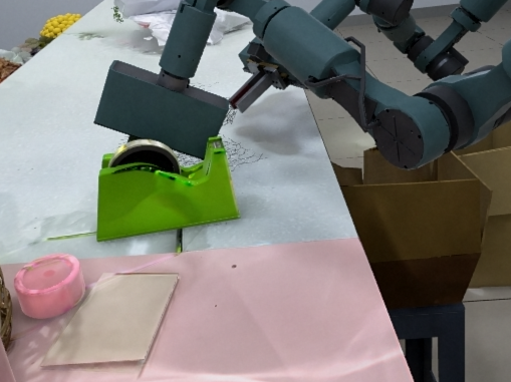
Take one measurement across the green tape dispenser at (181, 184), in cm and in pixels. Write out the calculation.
Physical size ≈ 15.2 cm
Edge pixels: (97, 198), (230, 176)
Size in the image = √((230 − 97)² + (198 − 176)²) = 135 px
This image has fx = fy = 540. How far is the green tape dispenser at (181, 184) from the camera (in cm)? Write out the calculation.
Depth = focal length × physical size ÷ size in the image = 540 × 15.2 ÷ 135 = 60.8 cm
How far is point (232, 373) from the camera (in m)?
0.426
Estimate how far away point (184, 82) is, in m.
0.656
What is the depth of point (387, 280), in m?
0.918
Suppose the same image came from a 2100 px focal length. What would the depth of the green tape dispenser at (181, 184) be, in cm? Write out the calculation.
Depth = focal length × physical size ÷ size in the image = 2100 × 15.2 ÷ 135 = 236.4 cm
